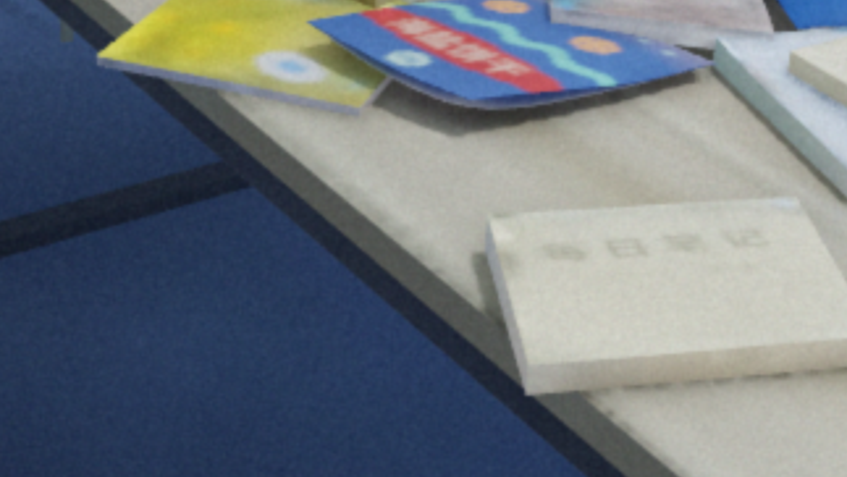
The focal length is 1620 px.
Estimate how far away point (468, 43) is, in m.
1.107
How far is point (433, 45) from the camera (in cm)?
110.0
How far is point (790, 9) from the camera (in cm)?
122.0
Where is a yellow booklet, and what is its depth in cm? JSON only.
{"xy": [239, 17], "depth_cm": 115.8}
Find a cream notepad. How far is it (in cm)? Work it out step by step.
Position in the image: (727, 297)
Endpoints: (500, 305), (841, 276)
Size in pixels = √((841 - 500)² + (305 - 276)²) = 342 px
Physical size ≈ 19.2 cm
Distance = focal length × physical size / size in pixels = 1620 × 19.2 / 342 = 90.9 cm
